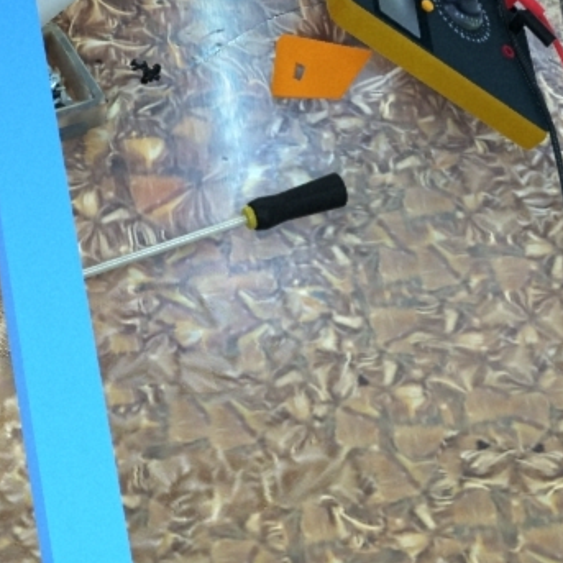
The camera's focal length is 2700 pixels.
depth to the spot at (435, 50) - 2.0 meters
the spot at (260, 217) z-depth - 2.0 meters
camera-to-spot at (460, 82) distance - 2.0 meters
